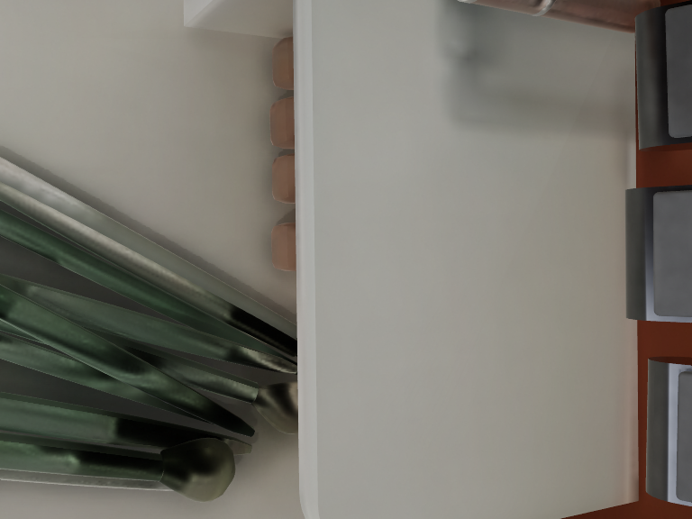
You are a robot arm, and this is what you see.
For pixel (289,266) and pixel (476,129), how much farther from the camera is the first in millimetres? Return JSON.
=> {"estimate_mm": 68}
For the makeup brush at (38,189) and pixel (480,160), how much farther from the camera is the first in millimetres? Return JSON.
=> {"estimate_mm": 34}
What's the camera depth reading for pixel (532,501) in millimetres? Return JSON.
=> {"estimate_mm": 235}
Range to pixel (113,322) in millimetres? Return JSON.
=> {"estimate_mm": 264}
Where along the depth axis is pixel (309,408), counting from the camera in millimetres? Return JSON.
=> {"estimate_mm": 205}
is the camera less than 150 millimetres away from pixel (88,216)
Return JSON.
=> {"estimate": false}
